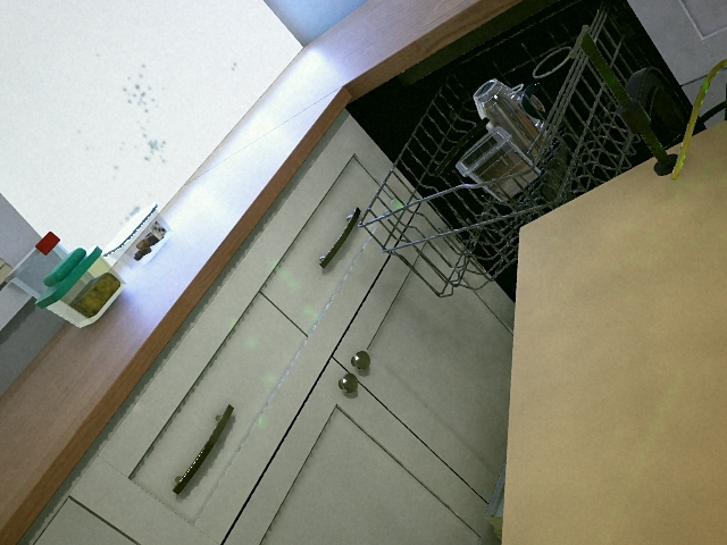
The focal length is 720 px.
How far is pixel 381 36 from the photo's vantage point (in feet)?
4.722

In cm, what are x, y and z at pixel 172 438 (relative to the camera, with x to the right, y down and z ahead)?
(-27.4, 23.8, 104.0)

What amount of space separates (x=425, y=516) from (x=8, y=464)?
69.7cm

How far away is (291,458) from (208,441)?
0.165 metres

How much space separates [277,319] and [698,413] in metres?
0.803

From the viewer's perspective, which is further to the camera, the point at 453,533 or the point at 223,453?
the point at 453,533

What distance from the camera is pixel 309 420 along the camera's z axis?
1185 millimetres

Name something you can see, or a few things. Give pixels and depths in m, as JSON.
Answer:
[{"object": "clear food container", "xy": [118, 239], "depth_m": 1.439}, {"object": "drawer", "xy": [197, 449], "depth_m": 1.061}]

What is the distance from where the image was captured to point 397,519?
1270 mm

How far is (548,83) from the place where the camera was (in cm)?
113.6

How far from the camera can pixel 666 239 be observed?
0.627 meters

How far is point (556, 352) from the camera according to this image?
2.037ft

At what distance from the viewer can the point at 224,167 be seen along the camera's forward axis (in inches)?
63.56

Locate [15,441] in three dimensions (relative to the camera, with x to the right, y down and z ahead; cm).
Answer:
(-53.3, 25.8, 111.6)

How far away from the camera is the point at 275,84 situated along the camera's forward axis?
2.037 m

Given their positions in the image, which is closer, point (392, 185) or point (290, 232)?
point (290, 232)

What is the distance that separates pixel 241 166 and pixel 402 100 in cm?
36.1

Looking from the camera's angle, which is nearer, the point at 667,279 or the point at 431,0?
the point at 667,279
